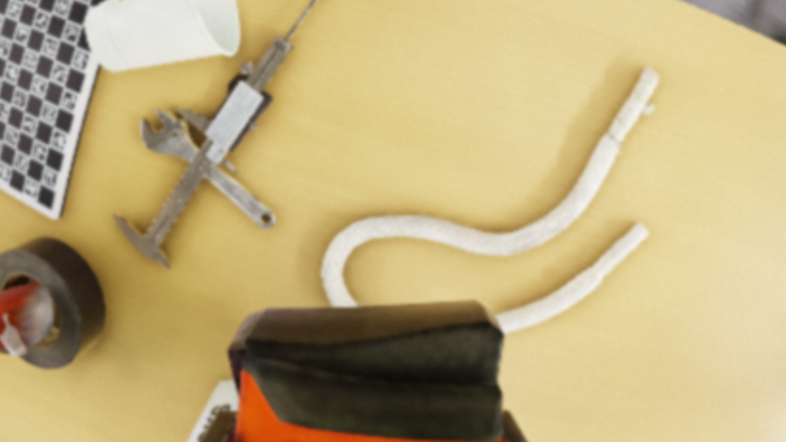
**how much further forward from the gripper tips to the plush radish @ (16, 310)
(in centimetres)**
25 centimetres

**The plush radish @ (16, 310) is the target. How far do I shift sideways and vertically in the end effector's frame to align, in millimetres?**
left: 308 millimetres, down: 55 millimetres

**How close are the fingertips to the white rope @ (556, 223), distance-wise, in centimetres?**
31 centimetres

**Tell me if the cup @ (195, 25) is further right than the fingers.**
no

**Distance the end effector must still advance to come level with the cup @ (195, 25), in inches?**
9 inches

